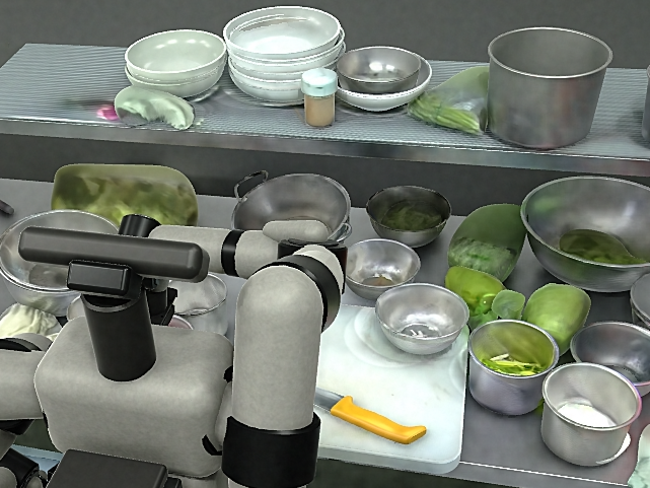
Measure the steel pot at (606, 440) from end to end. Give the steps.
Physical span ≈ 15.7 cm
Edge pixels: (590, 465), (593, 363)
Span in pixels = sqrt((593 - 590)^2 + (465 - 363)^2) = 102 px
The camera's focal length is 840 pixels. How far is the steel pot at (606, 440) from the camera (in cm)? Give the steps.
Depth = focal length * physical span / span in pixels = 840 * 15.7 / 102 = 129.3 cm
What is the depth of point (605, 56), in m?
1.16
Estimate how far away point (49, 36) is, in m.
2.73
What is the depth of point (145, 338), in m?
0.81
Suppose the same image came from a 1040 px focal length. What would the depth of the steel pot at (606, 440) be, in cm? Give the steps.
Depth = focal length * physical span / span in pixels = 1040 * 15.7 / 102 = 160.1 cm
